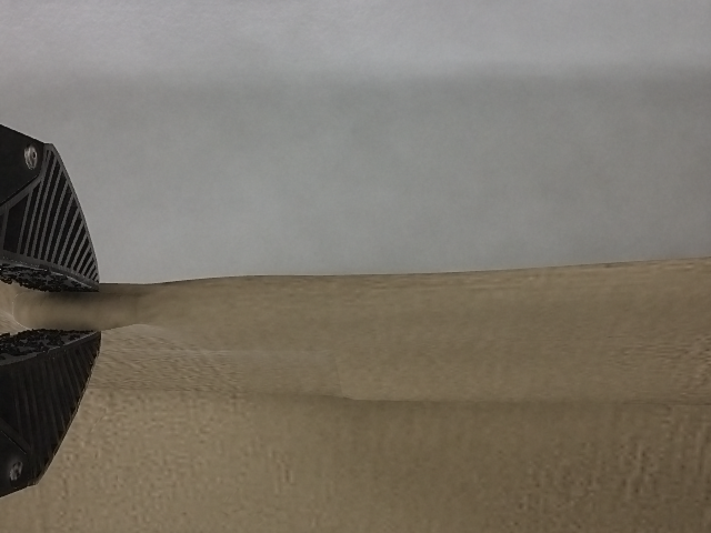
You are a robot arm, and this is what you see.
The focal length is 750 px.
Given 11cm, is the spot at (x=44, y=231) nearer the camera than that?
a) Yes
b) No
b

Could you estimate how far the spot at (x=424, y=419) is from the camera?
a) 12.9cm
b) 27.4cm
c) 6.0cm
d) 2.8cm
b

Quick one: depth of the spot at (x=23, y=324)?
a) 19.2cm
b) 39.3cm
a

How far from the spot at (x=44, y=231) is the spot at (x=103, y=191)?
a) 4.5cm
b) 2.7cm
c) 12.8cm
d) 7.6cm
c

What's the depth of the spot at (x=103, y=191) in this frame?
a) 28.1cm
b) 13.0cm
a

Camera distance of the spot at (x=258, y=79)?
a) 6.1cm
b) 26.9cm
c) 12.8cm
b

Depth estimate for the spot at (x=591, y=495), please.
a) 13.8cm
b) 27.4cm
c) 6.9cm
d) 54.4cm
b

How far is the spot at (x=227, y=124) from me, looking through this camera?
a) 17.6cm
b) 27.2cm
b

